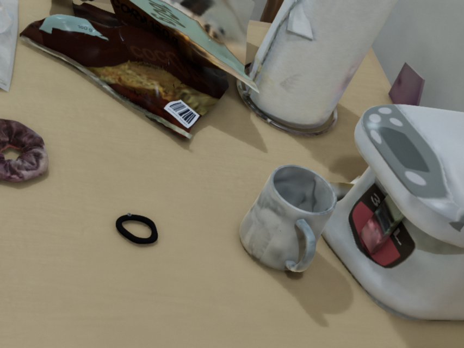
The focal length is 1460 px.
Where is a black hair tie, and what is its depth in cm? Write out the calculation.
Pixel: (127, 234)
Opposite edges: (115, 224), (157, 234)
Size in pixels = √((157 - 115)² + (234 - 224)²) = 43 px
Actual size ≈ 5.5 cm
Distance from the camera = focal length · actual size / size in pixels = 1460 · 5.5 / 43 = 186.7 cm
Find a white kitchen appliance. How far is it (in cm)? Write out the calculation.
Pixel: (432, 207)
Opposite edges: (429, 319), (457, 111)
Size in pixels = √((457 - 429)² + (319 - 111)²) = 210 px
Actual size ≈ 27.7 cm
Distance from the camera = focal length · actual size / size in pixels = 1460 · 27.7 / 210 = 192.6 cm
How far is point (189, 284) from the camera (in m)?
1.81
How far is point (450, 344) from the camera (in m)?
1.92
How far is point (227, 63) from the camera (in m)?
2.07
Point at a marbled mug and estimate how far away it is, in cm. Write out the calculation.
Pixel: (288, 191)
Opposite edges: (266, 265), (308, 168)
Size in pixels = √((308 - 266)² + (265 - 168)²) = 106 px
Actual size ≈ 13.8 cm
Distance from the camera = focal length · actual size / size in pixels = 1460 · 13.8 / 106 = 190.1 cm
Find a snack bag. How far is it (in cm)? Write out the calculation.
Pixel: (154, 55)
Opposite edges: (54, 14), (210, 108)
Size in pixels = √((210 - 54)² + (108 - 14)²) = 182 px
Actual size ≈ 25.5 cm
Distance from the camera = focal length · actual size / size in pixels = 1460 · 25.5 / 182 = 204.6 cm
